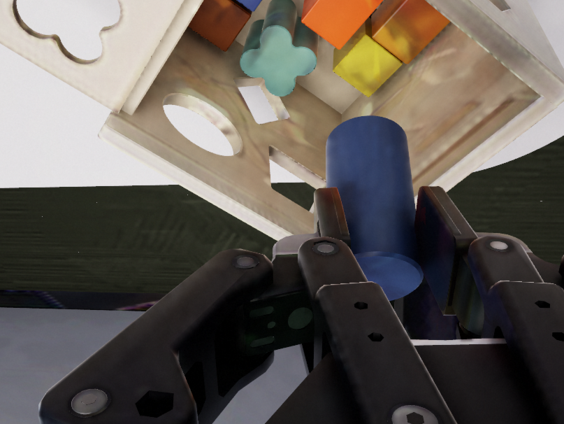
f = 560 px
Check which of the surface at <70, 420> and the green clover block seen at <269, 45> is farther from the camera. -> the green clover block seen at <269, 45>
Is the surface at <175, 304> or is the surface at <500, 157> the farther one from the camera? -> the surface at <500, 157>
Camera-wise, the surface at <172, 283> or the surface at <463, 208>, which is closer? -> the surface at <463, 208>
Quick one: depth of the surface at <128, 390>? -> 0.085 metres
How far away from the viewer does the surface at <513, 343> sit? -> 0.094 metres
